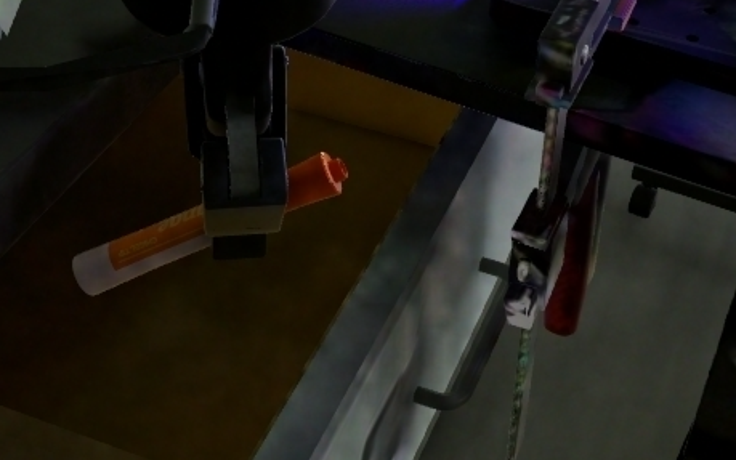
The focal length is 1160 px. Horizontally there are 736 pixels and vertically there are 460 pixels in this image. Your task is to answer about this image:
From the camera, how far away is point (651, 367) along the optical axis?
61.52 inches

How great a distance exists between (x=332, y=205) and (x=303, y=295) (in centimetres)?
8.1

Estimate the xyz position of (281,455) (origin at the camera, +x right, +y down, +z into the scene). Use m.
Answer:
(-0.032, 0.084, 0.431)

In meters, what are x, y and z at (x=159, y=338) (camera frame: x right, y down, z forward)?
(-0.114, 0.059, 0.636)

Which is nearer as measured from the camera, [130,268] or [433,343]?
[130,268]

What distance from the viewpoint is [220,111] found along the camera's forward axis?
0.369 metres

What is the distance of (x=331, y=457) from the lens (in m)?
0.459

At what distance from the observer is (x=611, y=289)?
1.674 meters

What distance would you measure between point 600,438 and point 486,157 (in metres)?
0.958

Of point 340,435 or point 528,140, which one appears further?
point 528,140

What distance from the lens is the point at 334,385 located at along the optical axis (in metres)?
0.457

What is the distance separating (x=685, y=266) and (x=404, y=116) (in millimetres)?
1056

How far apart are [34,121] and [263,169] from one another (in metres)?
0.180

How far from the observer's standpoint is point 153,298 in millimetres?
658

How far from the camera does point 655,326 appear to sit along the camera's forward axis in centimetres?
162.1

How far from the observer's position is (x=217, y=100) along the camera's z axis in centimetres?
36.7

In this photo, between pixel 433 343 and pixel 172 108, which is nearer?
pixel 433 343
